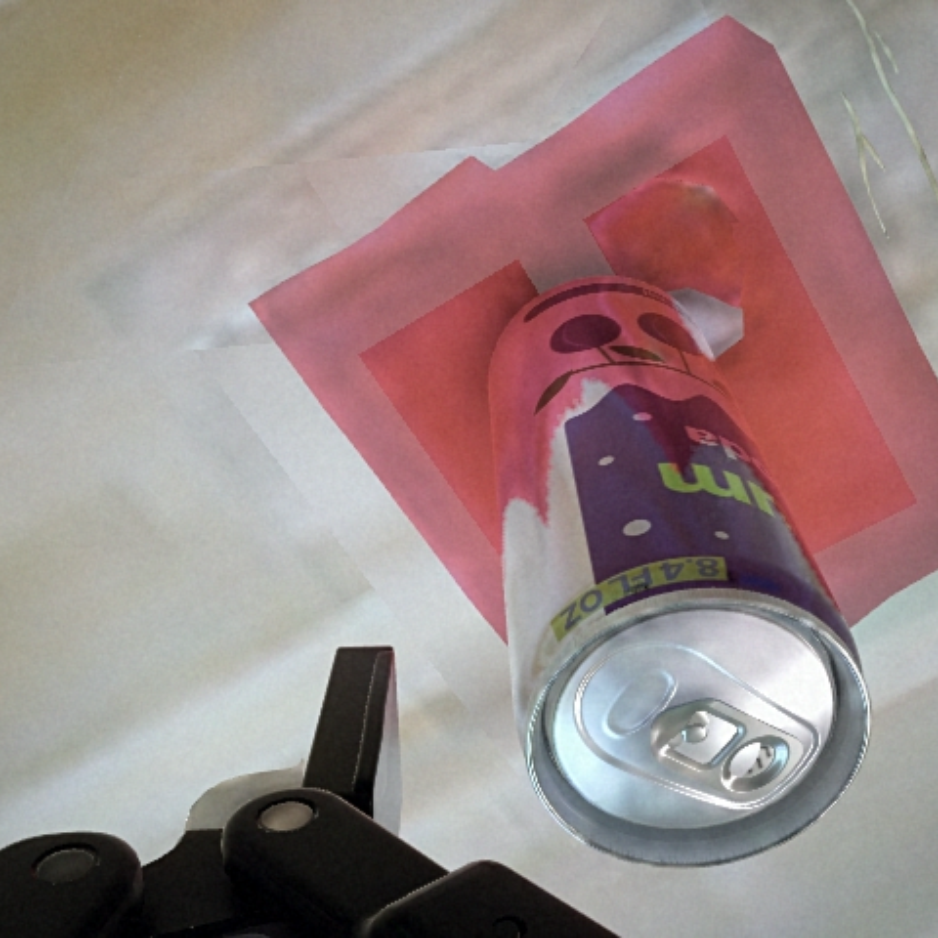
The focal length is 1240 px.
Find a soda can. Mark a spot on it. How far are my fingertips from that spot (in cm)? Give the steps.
Where the fingertips would meet: pixel (711, 660), depth: about 17.0 cm
Soda can: pixel (702, 759), depth: about 18.5 cm
Ahead = object depth - fingertip depth = 18.5 - 17.0 = 1.5 cm
Right of the fingertips: about 0.1 cm
Down from the fingertips: about 1.7 cm
Total distance = sqrt(ahead^2 + right^2 + down^2) = sqrt(1.5^2 + 0.1^2 + 1.7^2) = 2.3 cm
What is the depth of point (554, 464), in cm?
21.5
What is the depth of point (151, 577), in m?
0.328
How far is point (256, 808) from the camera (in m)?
0.113
